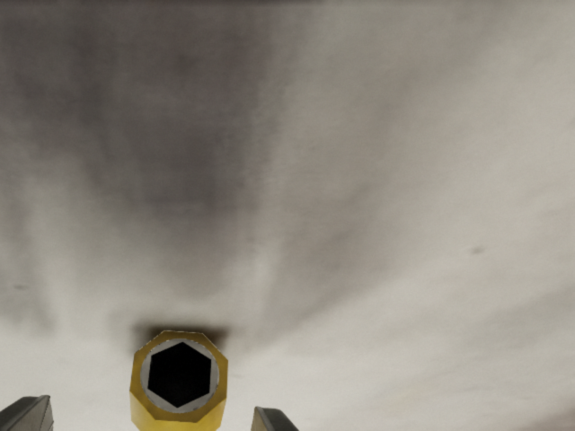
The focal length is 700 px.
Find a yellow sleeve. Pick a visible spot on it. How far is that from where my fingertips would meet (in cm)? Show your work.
Where the fingertips would meet: at (152, 395), depth ≈ 13.8 cm
Yellow sleeve: at (184, 375), depth ≈ 15.5 cm
Ahead = object depth - fingertip depth = 15.5 - 13.8 = 1.7 cm
Right of the fingertips ≈ 0.5 cm
Down from the fingertips ≈ 0.0 cm
Distance = √(ahead² + right² + down²) = √(1.7² + 0.5² + 0.0²) = 1.8 cm
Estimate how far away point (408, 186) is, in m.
0.11
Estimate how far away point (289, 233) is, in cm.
12.0
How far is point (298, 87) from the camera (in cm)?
9.3
